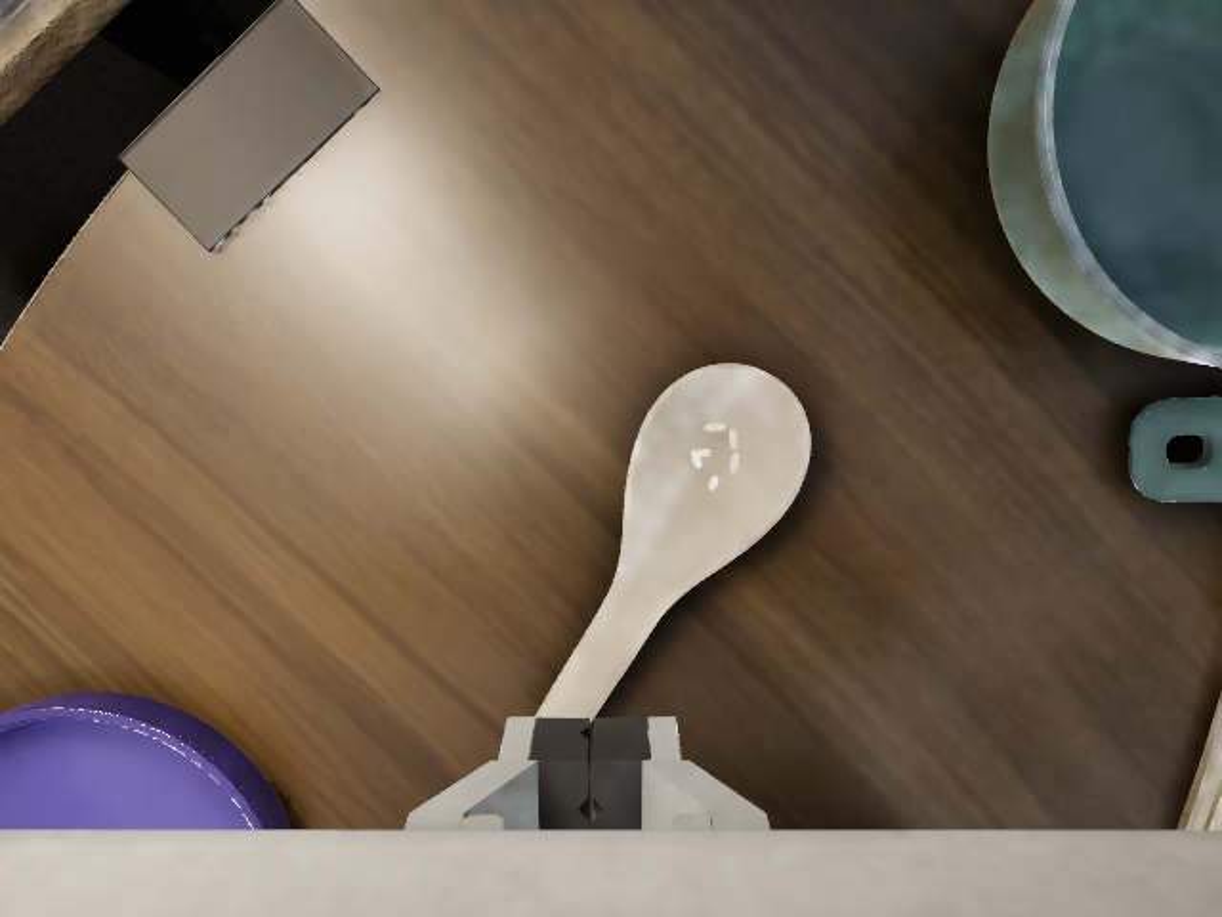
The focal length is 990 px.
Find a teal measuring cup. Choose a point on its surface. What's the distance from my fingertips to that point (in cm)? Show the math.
Where the fingertips would meet: at (592, 748), depth ≈ 17.9 cm
Teal measuring cup: at (1177, 419), depth ≈ 21.5 cm
Forward = object depth − fingertip depth = 21.5 − 17.9 = 3.6 cm
Right of the fingertips ≈ 12.6 cm
Down from the fingertips ≈ -6.1 cm
Total distance = √(forward² + right² + down²) = √(3.6² + 12.6² + (-6.1)²) = 14.5 cm
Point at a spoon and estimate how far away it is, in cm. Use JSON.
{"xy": [718, 463], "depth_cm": 22.5}
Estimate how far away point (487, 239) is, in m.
0.221
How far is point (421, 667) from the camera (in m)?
0.232
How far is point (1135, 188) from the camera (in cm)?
21.7
